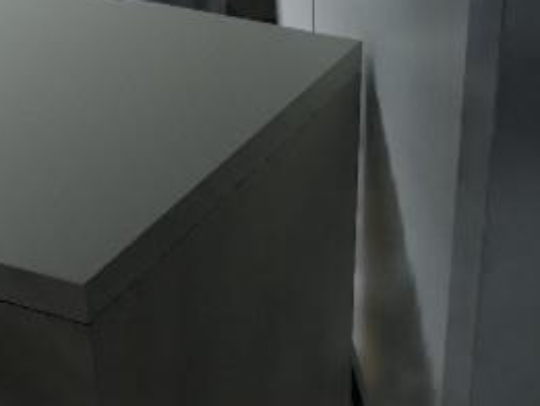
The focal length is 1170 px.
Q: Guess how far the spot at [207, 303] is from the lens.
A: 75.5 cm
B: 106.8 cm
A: A
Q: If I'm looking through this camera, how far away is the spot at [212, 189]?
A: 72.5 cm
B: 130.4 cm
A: A
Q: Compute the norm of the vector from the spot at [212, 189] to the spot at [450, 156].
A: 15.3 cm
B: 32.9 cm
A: A
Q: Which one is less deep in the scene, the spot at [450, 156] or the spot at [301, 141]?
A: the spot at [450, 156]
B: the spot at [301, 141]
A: A
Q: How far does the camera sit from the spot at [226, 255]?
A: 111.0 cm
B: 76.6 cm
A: B
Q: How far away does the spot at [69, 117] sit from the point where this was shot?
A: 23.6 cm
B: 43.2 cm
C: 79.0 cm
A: C
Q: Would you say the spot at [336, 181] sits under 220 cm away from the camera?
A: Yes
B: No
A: A
